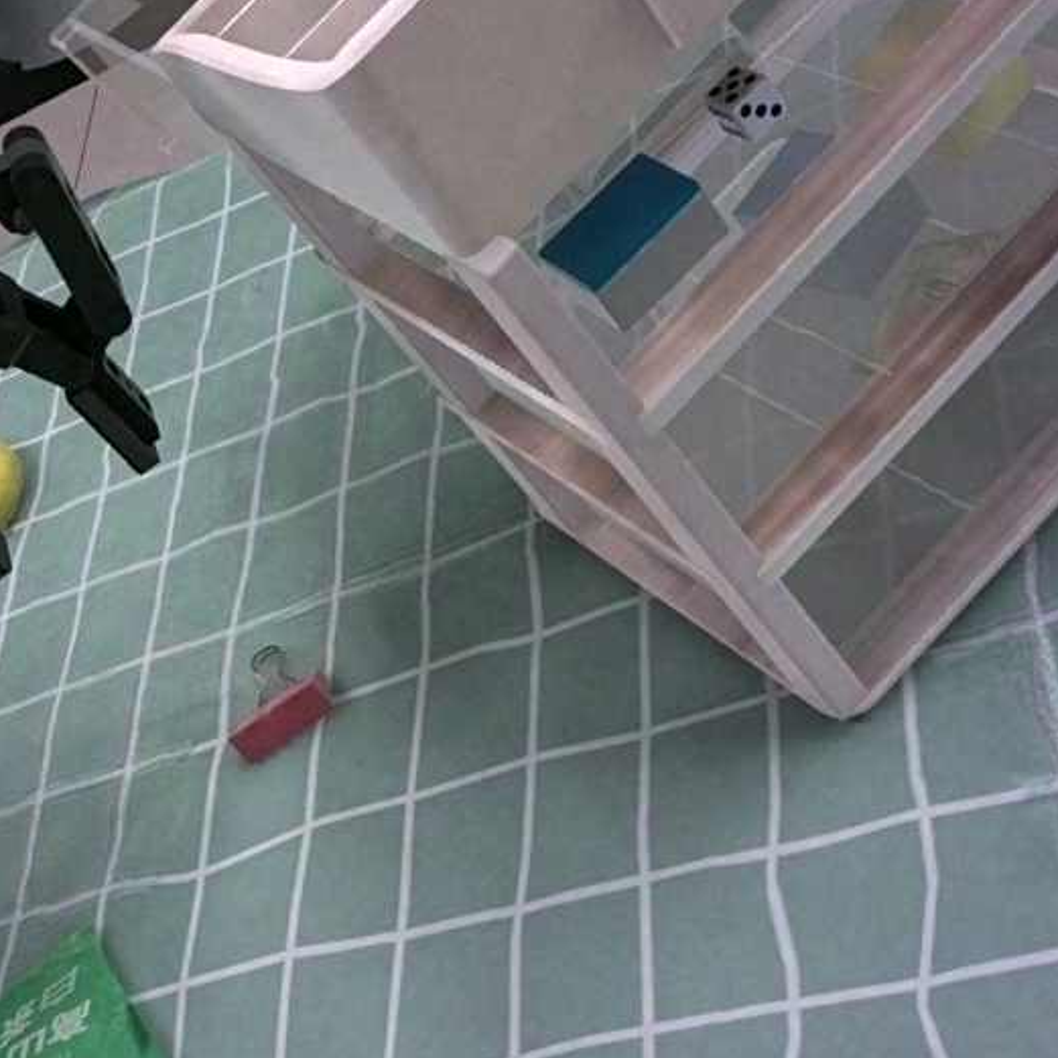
Input: Can the hand, opened 2 inches, get around the rectangular block seen at (x=667, y=234)?
a: Yes
b: No
Output: a
Input: How long is it, the rectangular block seen at (x=667, y=234)?
a: 1 inch
b: 2 inches
Output: b
Input: distance camera the rectangular block seen at (x=667, y=234)
a: 24 inches
b: 112 inches
c: 11 inches
d: 52 inches
Output: a
Input: Measure the white die seen at (x=750, y=116) to the rectangular block seen at (x=667, y=234), straight line.
a: 5 inches
b: 1 inch
c: 3 inches
d: 2 inches
Output: d
